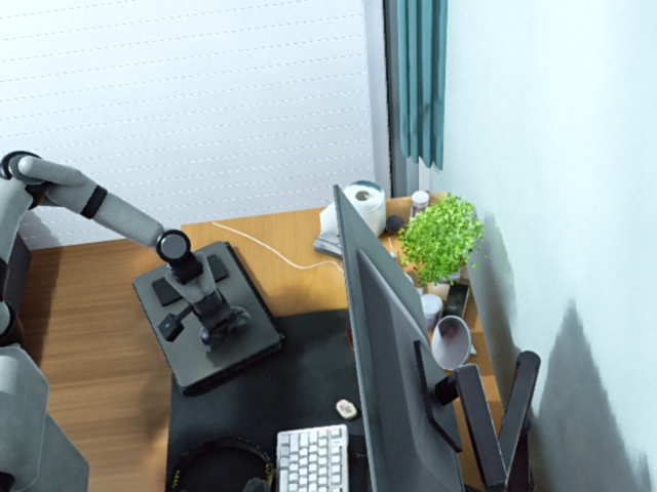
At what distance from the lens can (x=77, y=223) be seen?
280.0cm

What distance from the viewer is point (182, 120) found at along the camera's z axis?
2.47 meters

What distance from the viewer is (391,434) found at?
2.734 feet

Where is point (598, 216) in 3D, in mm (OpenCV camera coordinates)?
(365, -40, 1018)

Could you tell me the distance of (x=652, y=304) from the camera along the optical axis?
0.88 metres

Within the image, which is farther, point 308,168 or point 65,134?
point 308,168

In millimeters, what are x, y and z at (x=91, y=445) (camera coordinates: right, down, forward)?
(-733, 619, 2336)

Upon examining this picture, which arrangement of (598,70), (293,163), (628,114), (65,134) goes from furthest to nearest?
(293,163) → (65,134) → (598,70) → (628,114)

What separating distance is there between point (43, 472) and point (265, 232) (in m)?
0.80

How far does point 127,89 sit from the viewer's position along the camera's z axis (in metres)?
2.36

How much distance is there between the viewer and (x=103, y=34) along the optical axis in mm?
2201

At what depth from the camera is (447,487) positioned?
909mm

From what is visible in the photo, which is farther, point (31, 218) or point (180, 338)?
point (31, 218)

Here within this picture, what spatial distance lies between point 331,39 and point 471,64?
2.152ft

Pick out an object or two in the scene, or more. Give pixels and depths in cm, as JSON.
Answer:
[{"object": "green plant", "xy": [442, 241], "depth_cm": 157.9}, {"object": "black headphones", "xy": [258, 487], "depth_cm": 135.5}]

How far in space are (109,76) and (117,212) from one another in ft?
3.63

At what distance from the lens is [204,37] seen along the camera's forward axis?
88.07 inches

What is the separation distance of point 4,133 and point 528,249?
5.894ft
